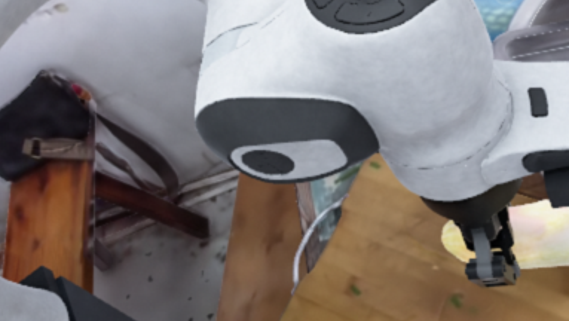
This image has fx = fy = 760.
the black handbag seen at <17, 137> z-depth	1.5m
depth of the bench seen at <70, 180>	1.5m
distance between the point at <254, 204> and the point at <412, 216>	0.5m
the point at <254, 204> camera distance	1.3m
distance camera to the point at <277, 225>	1.3m
